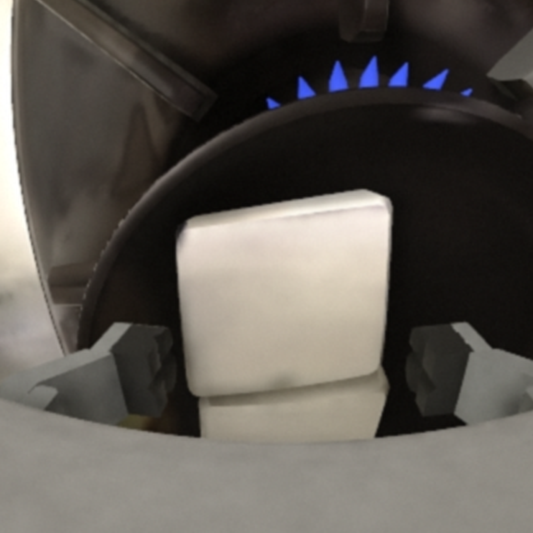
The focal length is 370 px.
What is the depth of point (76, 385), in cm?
6.2
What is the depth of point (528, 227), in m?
0.112
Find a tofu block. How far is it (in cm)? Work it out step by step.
Location: (254, 296)
Edges: (179, 305), (387, 281)
Span in pixels = sqrt((387 - 179)^2 + (305 - 281)^2) = 209 px
Real span ≈ 5.2 cm
Distance from the camera = focal length * real span / span in pixels = 370 * 5.2 / 209 = 9.2 cm
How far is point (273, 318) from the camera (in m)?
0.088
